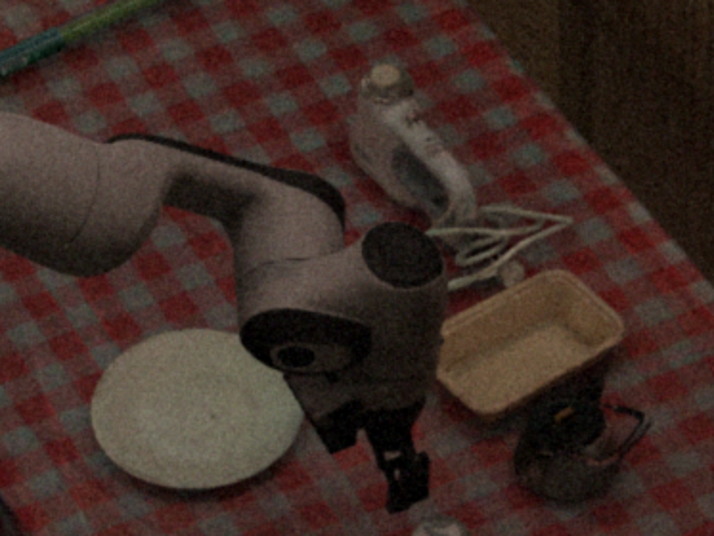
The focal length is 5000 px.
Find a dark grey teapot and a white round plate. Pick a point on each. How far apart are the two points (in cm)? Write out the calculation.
Dark grey teapot: pixel (544, 464), depth ≈ 470.3 cm
White round plate: pixel (223, 408), depth ≈ 481.1 cm
Gap across the image ≈ 31.0 cm
Depth gap = 481.1 - 470.3 = 10.8 cm
Straight-line distance = √(gap across the image² + depth gap²) = √(31.0² + 10.8²) = 32.8 cm
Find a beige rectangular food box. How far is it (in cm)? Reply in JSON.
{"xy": [485, 351], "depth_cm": 485.7}
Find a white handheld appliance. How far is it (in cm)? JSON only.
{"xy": [401, 125], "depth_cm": 495.4}
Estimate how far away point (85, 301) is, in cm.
492.1
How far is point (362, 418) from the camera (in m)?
4.366
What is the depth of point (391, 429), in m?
4.373
